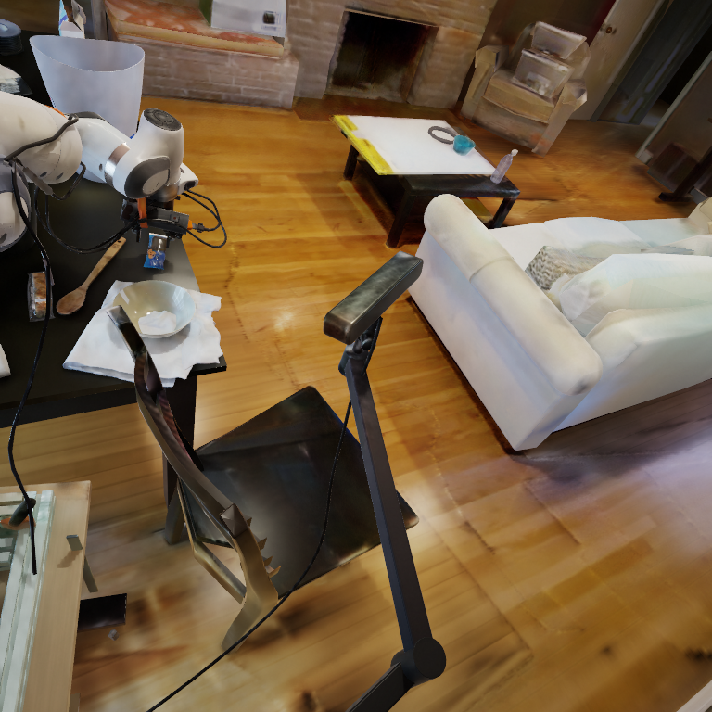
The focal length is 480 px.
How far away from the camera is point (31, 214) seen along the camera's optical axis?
110.4 cm

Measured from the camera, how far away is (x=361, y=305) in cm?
50.9

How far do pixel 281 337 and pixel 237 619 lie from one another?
49.00 inches

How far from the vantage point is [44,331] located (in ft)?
2.28

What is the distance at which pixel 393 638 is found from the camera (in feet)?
5.01

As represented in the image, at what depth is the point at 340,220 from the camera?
2.98m

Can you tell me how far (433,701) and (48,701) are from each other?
1.16 metres

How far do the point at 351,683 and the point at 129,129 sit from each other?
5.570 ft

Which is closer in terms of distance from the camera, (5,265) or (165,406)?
(165,406)

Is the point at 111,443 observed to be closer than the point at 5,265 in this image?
No

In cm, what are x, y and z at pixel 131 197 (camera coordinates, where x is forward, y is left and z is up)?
(92.7, 43.1, 30.5)

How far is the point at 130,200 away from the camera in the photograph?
3.313ft

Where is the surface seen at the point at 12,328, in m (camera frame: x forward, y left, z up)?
(1.008, 0.716, 0.057)

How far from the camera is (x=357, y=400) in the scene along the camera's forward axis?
56.8cm

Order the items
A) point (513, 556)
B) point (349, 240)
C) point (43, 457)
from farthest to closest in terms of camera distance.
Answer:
point (349, 240)
point (513, 556)
point (43, 457)

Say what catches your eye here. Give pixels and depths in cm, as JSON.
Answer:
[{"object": "blue snack packet", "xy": [152, 260], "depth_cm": 122.8}, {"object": "black chair", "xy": [281, 480], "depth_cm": 128.2}, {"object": "bowl", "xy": [166, 295], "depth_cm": 110.8}, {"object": "brown spoon", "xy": [67, 303], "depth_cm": 108.0}]

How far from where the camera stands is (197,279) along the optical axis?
2313mm

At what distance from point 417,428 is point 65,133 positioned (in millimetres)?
1688
